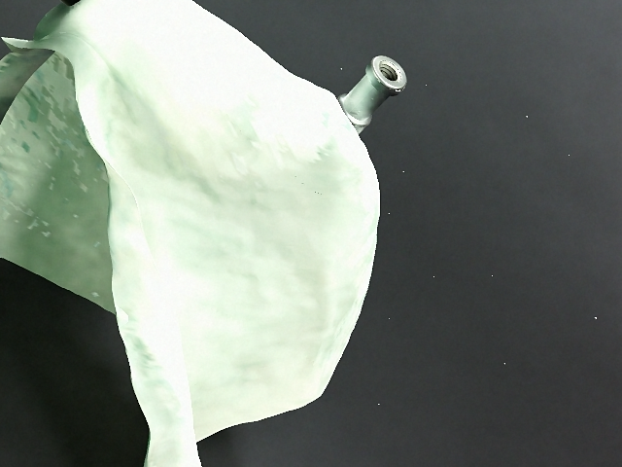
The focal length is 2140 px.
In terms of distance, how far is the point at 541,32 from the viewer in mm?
1080

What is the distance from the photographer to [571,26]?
1091 millimetres

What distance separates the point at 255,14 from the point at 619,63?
19.4cm

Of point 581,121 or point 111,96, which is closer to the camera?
point 111,96

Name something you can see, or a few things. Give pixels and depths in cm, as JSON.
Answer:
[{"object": "white cloth", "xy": [133, 121], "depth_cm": 74.5}]

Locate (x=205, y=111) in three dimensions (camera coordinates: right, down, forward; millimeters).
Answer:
(-37, -42, 742)

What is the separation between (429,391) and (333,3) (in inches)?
9.05

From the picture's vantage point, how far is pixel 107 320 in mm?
876

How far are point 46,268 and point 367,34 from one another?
0.27 meters

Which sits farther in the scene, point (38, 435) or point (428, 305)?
point (428, 305)

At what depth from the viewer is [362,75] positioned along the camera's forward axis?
101.8 centimetres

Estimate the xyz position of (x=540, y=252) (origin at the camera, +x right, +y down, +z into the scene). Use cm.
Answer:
(10.5, 0.9, 98.0)

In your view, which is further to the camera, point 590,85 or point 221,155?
point 590,85

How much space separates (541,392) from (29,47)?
0.30 meters

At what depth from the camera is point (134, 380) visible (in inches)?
30.29

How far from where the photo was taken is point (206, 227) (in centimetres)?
76.5

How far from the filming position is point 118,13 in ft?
2.40

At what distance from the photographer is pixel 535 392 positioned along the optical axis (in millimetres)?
924
